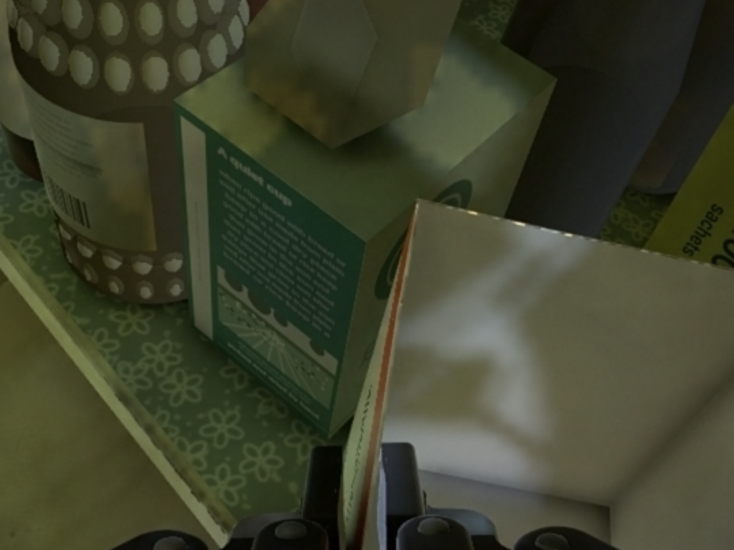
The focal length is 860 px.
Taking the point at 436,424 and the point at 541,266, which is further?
the point at 436,424

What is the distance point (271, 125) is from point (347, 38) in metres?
0.03

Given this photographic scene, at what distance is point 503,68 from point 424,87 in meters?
0.06

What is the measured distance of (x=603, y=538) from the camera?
0.28 m

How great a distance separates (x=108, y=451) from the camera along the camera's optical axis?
15.22 inches

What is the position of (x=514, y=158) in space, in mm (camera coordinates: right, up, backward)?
(47, 37, -273)

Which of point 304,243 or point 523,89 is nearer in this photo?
point 304,243

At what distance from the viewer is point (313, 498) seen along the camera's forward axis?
0.502ft

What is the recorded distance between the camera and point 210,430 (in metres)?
0.29

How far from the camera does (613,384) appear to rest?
233mm

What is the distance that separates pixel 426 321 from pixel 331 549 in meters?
0.09

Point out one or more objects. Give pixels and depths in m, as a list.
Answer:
- green tea box (323, 71): 0.224 m

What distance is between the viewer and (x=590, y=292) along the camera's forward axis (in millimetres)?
205

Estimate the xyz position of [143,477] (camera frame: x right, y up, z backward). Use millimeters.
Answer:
(-100, -91, -382)

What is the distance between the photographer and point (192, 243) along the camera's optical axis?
274 millimetres

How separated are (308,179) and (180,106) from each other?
41 millimetres

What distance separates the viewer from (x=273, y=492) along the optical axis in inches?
11.14

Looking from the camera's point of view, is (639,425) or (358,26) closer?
(358,26)
